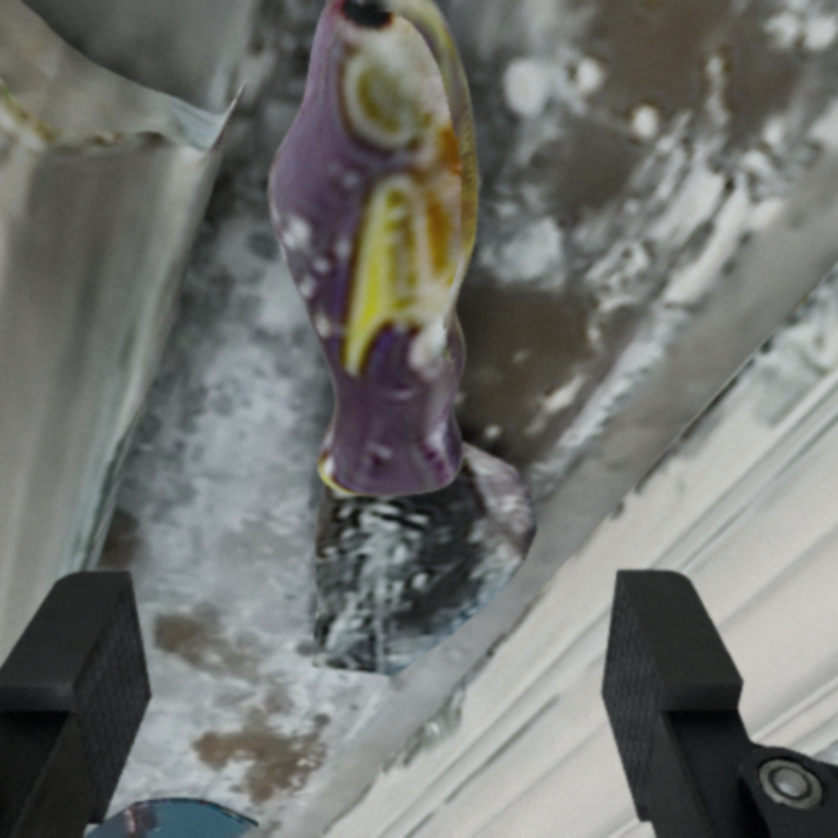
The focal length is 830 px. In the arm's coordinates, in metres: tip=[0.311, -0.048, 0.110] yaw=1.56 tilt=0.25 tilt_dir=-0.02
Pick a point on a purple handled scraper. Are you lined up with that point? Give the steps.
Purple handled scraper: at (411, 535)
Where the gripper would land: (387, 333)
Gap right in the picture: about 0.005 m
Gap up in the picture: about -0.065 m
Picture right, in the arm's axes = (cos(yaw), sin(yaw)) = (cos(1.56), sin(1.56)) = (0.011, 1.000)
Picture up, in the arm's axes = (-sin(yaw), cos(yaw)) = (-1.000, 0.011)
Move = gap right * picture right + gap up * picture up = 0.005 * (0.011, 1.000) + (-0.065) * (-1.000, 0.011) = (0.065, 0.004) m
Target = tip + move = (0.311, -0.048) + (0.065, 0.004) = (0.376, -0.044) m
Length of the move = sqrt(0.065^2 + 0.004^2) = 0.065 m
Lined up (within 0.02 m)? 0.065 >= 0.02, so no
